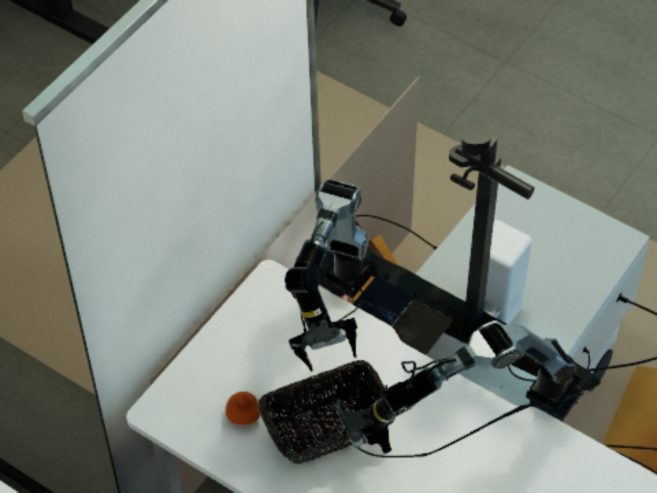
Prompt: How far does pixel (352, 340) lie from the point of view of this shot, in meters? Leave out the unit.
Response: 4.11

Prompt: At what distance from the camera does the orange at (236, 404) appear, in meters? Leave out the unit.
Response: 4.30

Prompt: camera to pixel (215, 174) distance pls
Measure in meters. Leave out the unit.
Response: 4.30

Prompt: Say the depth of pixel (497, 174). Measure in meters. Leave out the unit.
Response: 4.02

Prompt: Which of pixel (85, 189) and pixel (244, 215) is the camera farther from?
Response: pixel (244, 215)

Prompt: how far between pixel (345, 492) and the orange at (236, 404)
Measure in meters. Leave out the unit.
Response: 0.34

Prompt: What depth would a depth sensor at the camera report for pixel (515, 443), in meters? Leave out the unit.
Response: 4.30

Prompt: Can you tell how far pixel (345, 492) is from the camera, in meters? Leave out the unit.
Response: 4.22

